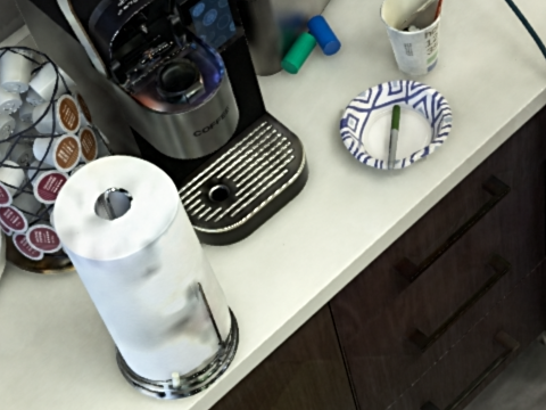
Prompt: How far apart, point to point, are the coffee maker drip tray at (278, 172) and the paper towel roll at (135, 278)?
Response: About 0.40 m

Prompt: How much is the distance from the point at (149, 354) to the pod carousel at (14, 202)?
Response: About 0.30 m

Prompt: Is the pod carousel at (14, 202) in excess of 3 m from the lens? (Y/N)
Response: N

Prompt: Estimate how far from the lens the paper towel roll at (135, 278) is.
Response: About 1.52 m

Prompt: So how far away from us is the coffee maker drip tray at (278, 172) in this picture?
Response: About 1.87 m

Prompt: How far does the point at (453, 367) sit from the point at (481, 337)?
Response: About 0.07 m

Prompt: Can you tell how far the point at (149, 354) is from the camera?
Response: About 1.66 m

